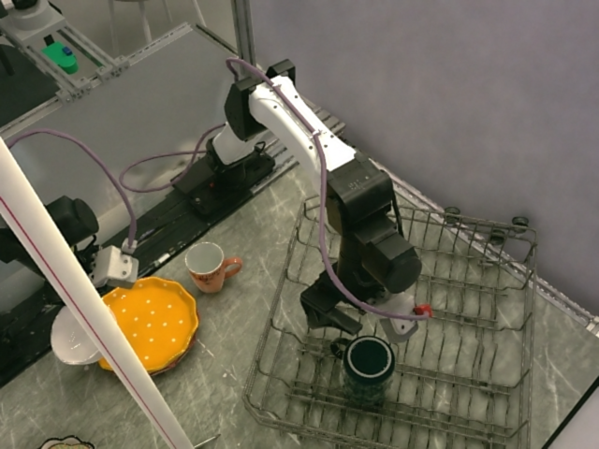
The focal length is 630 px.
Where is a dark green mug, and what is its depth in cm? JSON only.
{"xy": [365, 384], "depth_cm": 98.2}
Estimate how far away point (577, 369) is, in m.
1.081
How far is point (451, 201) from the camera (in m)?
1.309
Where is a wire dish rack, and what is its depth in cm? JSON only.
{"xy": [493, 238], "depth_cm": 119.5}
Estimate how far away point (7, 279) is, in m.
1.222
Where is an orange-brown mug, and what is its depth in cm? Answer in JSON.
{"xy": [197, 265], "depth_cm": 118.4}
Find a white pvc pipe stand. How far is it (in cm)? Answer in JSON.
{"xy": [36, 235], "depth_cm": 42.7}
